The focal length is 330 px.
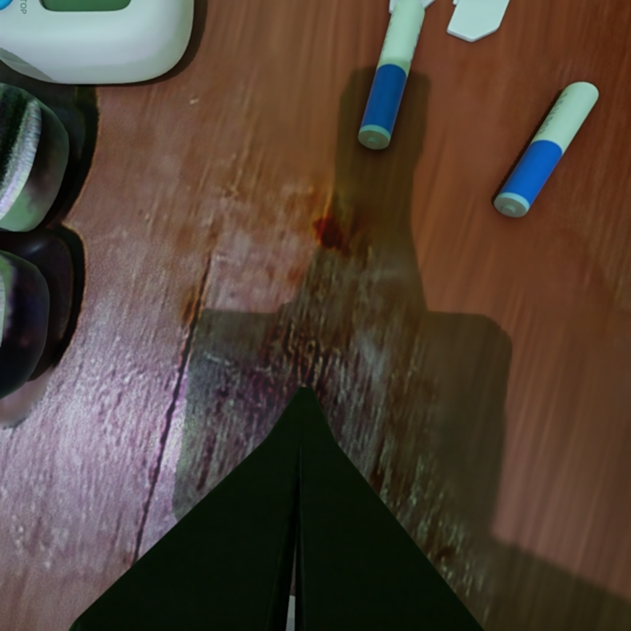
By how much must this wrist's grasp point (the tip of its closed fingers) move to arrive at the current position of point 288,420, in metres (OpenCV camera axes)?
(-0.003, -0.003, -0.028)

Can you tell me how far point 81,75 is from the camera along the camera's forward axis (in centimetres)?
10.3

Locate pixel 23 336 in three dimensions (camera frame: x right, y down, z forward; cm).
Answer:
(-8.4, 0.6, 9.5)

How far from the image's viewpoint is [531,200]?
0.10 meters

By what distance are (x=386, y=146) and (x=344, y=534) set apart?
0.11m

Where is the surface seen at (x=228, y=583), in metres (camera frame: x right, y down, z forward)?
(-0.010, 0.030, 0.037)

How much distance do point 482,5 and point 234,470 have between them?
15.9 cm

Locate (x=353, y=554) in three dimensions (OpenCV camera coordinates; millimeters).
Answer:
(5, 31, 42)

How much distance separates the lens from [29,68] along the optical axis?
0.330 feet

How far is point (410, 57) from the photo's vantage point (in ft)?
0.34

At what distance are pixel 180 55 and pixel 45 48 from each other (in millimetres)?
37

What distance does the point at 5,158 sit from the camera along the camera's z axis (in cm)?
9.3

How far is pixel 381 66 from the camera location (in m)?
0.10

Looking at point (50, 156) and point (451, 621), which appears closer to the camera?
point (451, 621)

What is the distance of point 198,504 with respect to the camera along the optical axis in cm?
5.0

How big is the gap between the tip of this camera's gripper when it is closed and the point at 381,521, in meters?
0.06

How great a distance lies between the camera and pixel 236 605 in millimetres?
35

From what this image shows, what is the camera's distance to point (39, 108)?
0.314 ft

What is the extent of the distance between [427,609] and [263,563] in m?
0.02

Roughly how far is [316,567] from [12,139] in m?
0.13

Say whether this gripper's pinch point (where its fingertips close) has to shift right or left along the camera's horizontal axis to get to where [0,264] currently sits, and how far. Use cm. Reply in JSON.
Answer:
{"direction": "left", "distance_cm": 8.2}

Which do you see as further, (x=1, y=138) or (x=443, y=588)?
(x=1, y=138)

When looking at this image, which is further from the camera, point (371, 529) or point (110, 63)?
point (110, 63)

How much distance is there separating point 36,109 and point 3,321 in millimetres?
61
